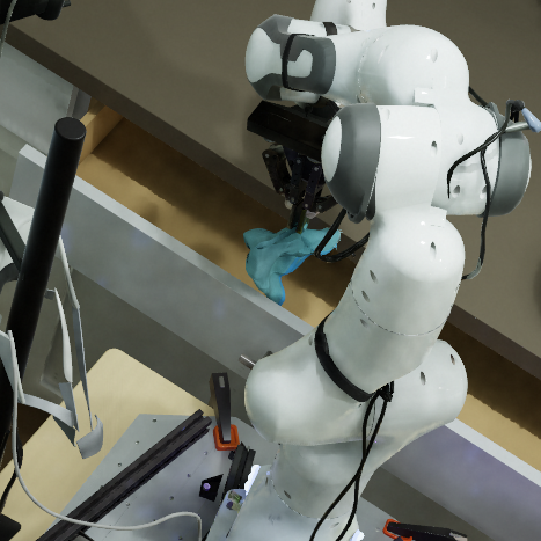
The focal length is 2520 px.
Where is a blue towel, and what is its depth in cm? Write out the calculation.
Location: (264, 260)
Opposite edges: (247, 231), (300, 264)
Size in pixels = √((300 − 247)² + (264 − 231)²) = 62 px
Actual size ≈ 8.0 cm
Depth = focal length × actual size / size in pixels = 2520 × 8.0 / 62 = 325.2 cm
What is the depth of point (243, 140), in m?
3.350
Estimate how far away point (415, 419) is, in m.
2.793
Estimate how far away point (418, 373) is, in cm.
278.2
